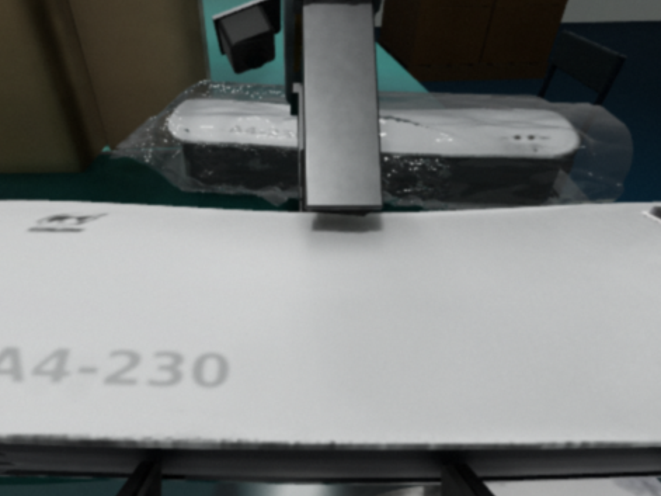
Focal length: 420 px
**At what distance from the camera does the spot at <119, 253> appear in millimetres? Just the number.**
149

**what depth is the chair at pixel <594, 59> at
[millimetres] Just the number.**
1137

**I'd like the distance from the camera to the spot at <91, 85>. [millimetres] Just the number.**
453

